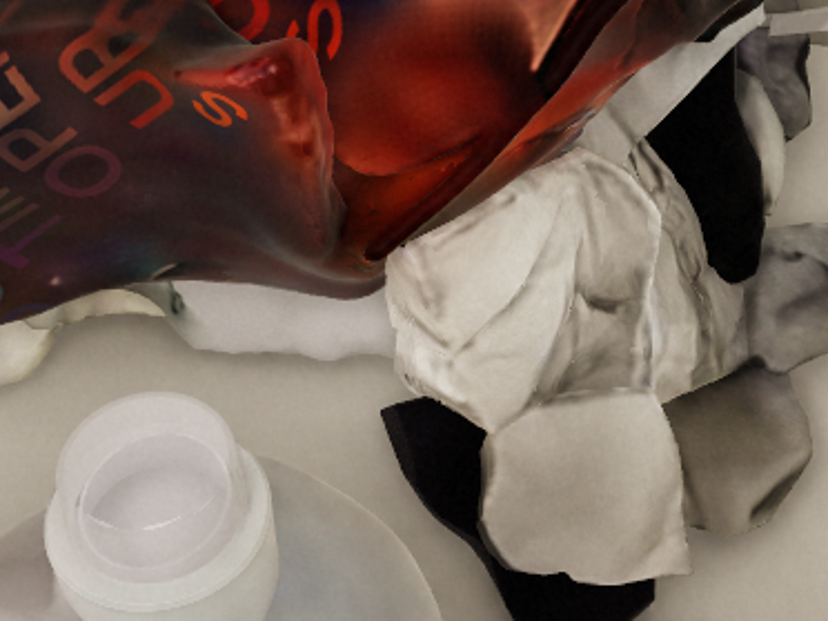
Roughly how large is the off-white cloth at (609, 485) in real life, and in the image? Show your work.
Physical size ≈ 8.7 cm
Edge pixels: (478, 502), (682, 477)
Apparent size = √((682 − 478)² + (502 − 477)²) = 206 px
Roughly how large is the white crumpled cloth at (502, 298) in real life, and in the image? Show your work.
Physical size ≈ 11.5 cm
Edge pixels: (392, 326), (656, 260)
Apparent size = √((656 − 392)² + (326 − 260)²) = 272 px
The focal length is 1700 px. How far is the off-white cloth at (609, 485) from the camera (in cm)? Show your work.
Depth = focal length × physical size / apparent size = 1700 × 8.7 / 206 = 71.8 cm
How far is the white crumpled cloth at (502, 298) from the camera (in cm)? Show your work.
Depth = focal length × physical size / apparent size = 1700 × 11.5 / 272 = 71.9 cm
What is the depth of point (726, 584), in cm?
75.7
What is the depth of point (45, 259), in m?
0.67
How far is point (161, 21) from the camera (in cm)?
62.7
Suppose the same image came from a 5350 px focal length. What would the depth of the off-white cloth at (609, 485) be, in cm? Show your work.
Depth = focal length × physical size / apparent size = 5350 × 8.7 / 206 = 225.9 cm
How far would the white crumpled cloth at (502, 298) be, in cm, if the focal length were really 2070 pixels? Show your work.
Depth = focal length × physical size / apparent size = 2070 × 11.5 / 272 = 87.5 cm
